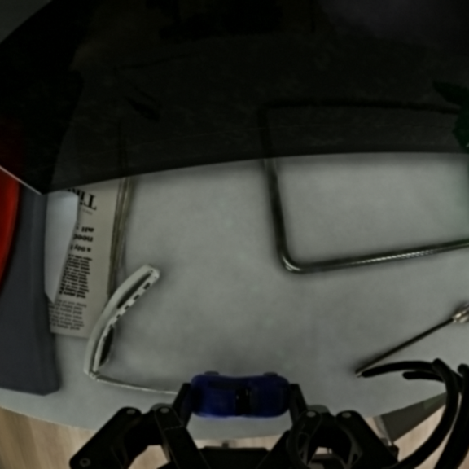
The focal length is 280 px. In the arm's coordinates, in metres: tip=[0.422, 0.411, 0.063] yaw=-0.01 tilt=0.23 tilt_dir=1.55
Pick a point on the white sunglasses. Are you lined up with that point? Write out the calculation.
White sunglasses: at (98, 355)
Going straight down, the gripper lands at: (243, 374)
Gap right in the picture: about -0.118 m
Gap up in the picture: about 0.016 m
Picture right, in the arm's axes = (cos(yaw), sin(yaw)) = (cos(-0.01), sin(-0.01)) = (1.000, -0.010)
Picture up, in the arm's axes = (-sin(yaw), cos(yaw)) = (0.010, 1.000)
Move = gap right * picture right + gap up * picture up = -0.118 * (1.000, -0.010) + 0.016 * (0.010, 1.000) = (-0.118, 0.017) m
New position = tip + move = (0.422, 0.411) + (-0.118, 0.017) = (0.304, 0.428) m
Distance to move = sqrt((-0.118)^2 + 0.017^2) = 0.119 m
Lined up (within 0.02 m)? 0.119 >= 0.02, so no
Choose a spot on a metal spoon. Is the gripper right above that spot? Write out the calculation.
Metal spoon: at (466, 311)
Going straight down, the gripper lands at: (243, 374)
Gap right in the picture: about 0.240 m
Gap up in the picture: about 0.042 m
Picture right, in the arm's axes = (cos(yaw), sin(yaw)) = (cos(-0.01), sin(-0.01)) = (1.000, -0.010)
Picture up, in the arm's axes = (-sin(yaw), cos(yaw)) = (0.010, 1.000)
Move = gap right * picture right + gap up * picture up = 0.240 * (1.000, -0.010) + 0.042 * (0.010, 1.000) = (0.240, 0.040) m
New position = tip + move = (0.422, 0.411) + (0.240, 0.040) = (0.662, 0.451) m
Distance to move = sqrt(0.240^2 + 0.040^2) = 0.243 m
Lined up (within 0.02 m)? 0.243 >= 0.02, so no
